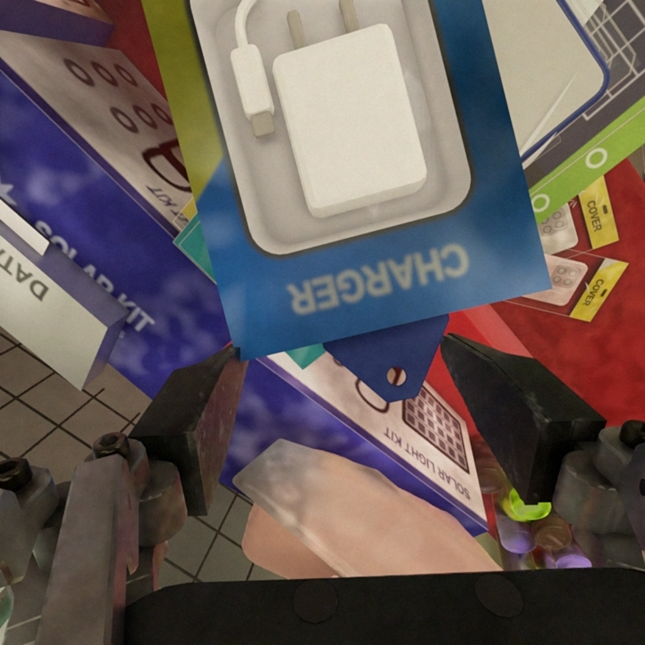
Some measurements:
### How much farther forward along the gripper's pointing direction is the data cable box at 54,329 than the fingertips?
~14.0 centimetres

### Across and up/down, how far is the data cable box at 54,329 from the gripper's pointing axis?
left by 19.5 centimetres and down by 5.1 centimetres

